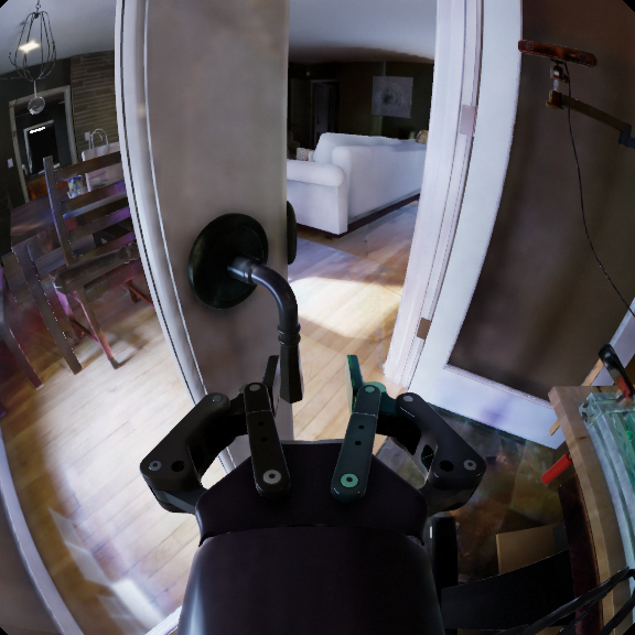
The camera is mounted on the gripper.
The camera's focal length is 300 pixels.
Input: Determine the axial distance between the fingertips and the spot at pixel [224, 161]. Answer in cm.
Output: 2 cm in the pointing direction.
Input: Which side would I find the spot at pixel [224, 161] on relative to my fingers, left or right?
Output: It's left for the spot at pixel [224, 161].
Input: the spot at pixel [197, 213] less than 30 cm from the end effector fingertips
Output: yes
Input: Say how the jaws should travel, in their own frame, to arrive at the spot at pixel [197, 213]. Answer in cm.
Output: You'd move 7 cm to the left, 10 cm up and 1 cm forward.
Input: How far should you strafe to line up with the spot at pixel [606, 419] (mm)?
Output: My estimate is 388 mm to the right.
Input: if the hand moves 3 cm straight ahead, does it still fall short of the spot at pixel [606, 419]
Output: no
